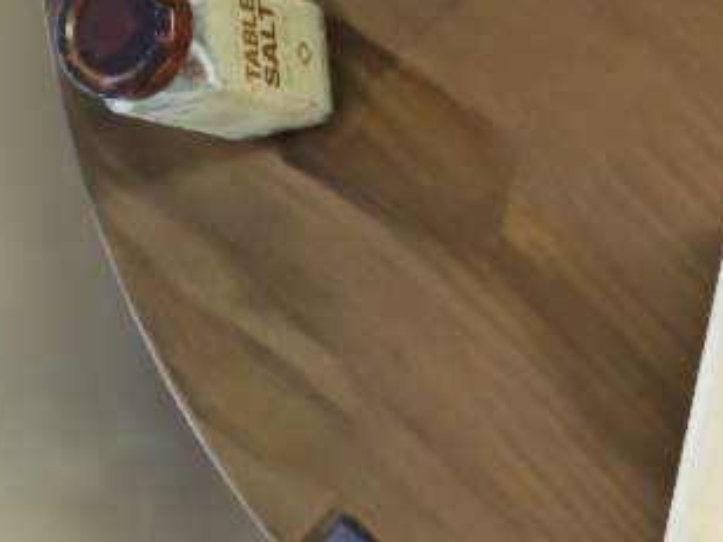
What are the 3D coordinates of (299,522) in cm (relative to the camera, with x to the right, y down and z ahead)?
(-2.1, 8.4, 95.5)

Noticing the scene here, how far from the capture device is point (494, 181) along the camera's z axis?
36.62 inches

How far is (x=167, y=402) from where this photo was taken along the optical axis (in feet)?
5.143

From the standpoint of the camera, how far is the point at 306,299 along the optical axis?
95.9 centimetres

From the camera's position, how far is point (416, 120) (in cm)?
94.5

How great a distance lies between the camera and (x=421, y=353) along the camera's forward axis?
93.8cm

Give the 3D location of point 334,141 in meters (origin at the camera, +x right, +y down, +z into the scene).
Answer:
(-0.009, -0.044, 0.959)

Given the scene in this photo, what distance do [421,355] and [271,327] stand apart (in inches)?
2.29

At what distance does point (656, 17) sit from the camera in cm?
90.8

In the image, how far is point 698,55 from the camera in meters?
0.900

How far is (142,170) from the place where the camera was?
3.260 ft

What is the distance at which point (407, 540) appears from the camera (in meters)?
0.936

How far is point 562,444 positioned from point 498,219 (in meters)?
0.077

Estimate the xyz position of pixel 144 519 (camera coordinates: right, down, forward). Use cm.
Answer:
(-11.7, 13.4, 152.1)
